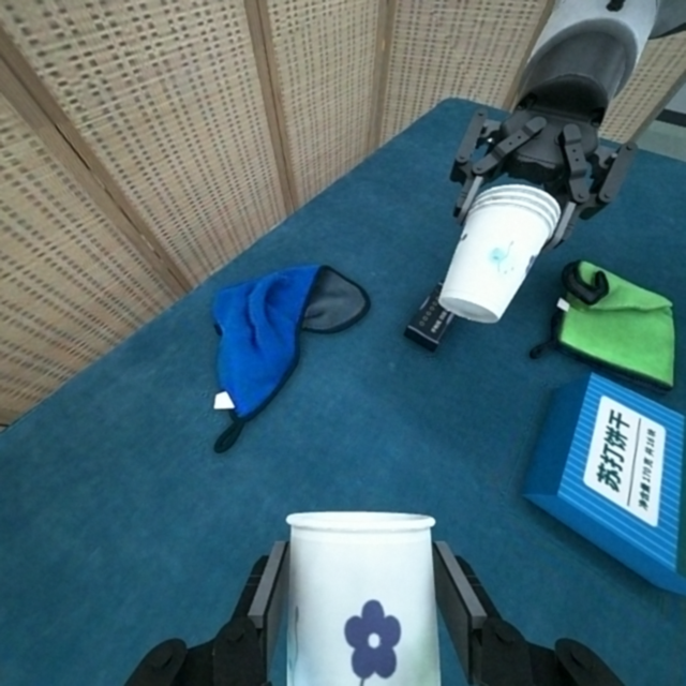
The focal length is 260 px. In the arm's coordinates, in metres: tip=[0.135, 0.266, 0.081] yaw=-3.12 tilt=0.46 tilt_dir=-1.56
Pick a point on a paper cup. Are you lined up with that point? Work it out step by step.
Paper cup: pixel (492, 225)
Spot straight below the gripper: (357, 549)
Offset right in the picture ≈ 0.111 m
Offset up in the picture ≈ 0.213 m
Picture right, in the arm's axes = (cos(yaw), sin(yaw)) = (cos(-3.12), sin(-3.12)) = (-1.000, -0.022)
Picture up, in the arm's axes = (-sin(yaw), cos(yaw)) = (0.022, -1.000)
Move = offset right × picture right + offset up × picture up = 0.111 × (-1.000, -0.022) + 0.213 × (0.022, -1.000) = (-0.106, -0.215) m
Target = tip + move = (0.135, 0.266) + (-0.106, -0.215) = (0.029, 0.051) m
Distance to move = √((-0.106)² + (-0.215)²) = 0.240 m
Lined up (within 0.02 m)? 0.240 ≥ 0.02, so no
